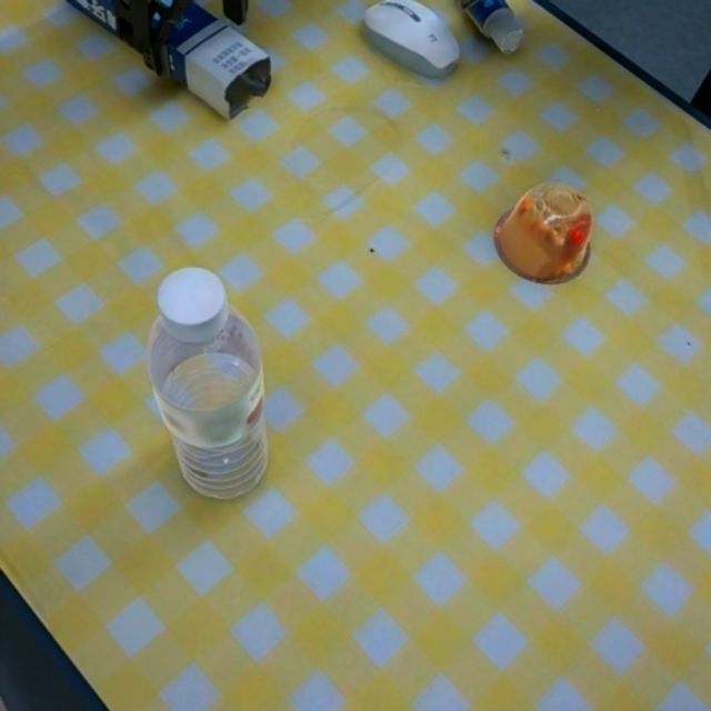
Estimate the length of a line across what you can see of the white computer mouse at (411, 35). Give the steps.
True span ~ 10.2 cm
Opposite edges: (369, 7), (455, 65)
Span in pixels = sqrt((455 - 369)**2 + (65 - 7)**2) = 104 px
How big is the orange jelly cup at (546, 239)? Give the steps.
True span ~ 8.0 cm
Opposite edges: (514, 272), (586, 200)
Span in pixels = sqrt((586 - 514)**2 + (272 - 200)**2) = 102 px
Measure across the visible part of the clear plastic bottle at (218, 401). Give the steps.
True span ~ 5.8 cm
Opposite edges: (161, 414), (264, 392)
Span in pixels = sqrt((264 - 161)**2 + (414 - 392)**2) = 105 px
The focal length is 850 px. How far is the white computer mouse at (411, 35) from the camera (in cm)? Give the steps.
Depth = focal length * true span / span in pixels = 850 * 10.2 / 104 = 83.4 cm
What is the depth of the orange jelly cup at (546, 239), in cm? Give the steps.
Depth = focal length * true span / span in pixels = 850 * 8.0 / 102 = 66.7 cm
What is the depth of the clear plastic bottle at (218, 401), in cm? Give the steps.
Depth = focal length * true span / span in pixels = 850 * 5.8 / 105 = 47.0 cm
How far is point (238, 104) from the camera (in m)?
0.75
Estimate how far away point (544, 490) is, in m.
0.61
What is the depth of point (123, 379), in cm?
61.7
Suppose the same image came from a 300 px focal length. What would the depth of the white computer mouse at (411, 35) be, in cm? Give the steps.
Depth = focal length * true span / span in pixels = 300 * 10.2 / 104 = 29.4 cm
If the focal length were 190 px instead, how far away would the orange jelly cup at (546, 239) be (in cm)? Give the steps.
Depth = focal length * true span / span in pixels = 190 * 8.0 / 102 = 14.9 cm
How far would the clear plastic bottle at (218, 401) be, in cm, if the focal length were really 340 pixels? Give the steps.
Depth = focal length * true span / span in pixels = 340 * 5.8 / 105 = 18.8 cm
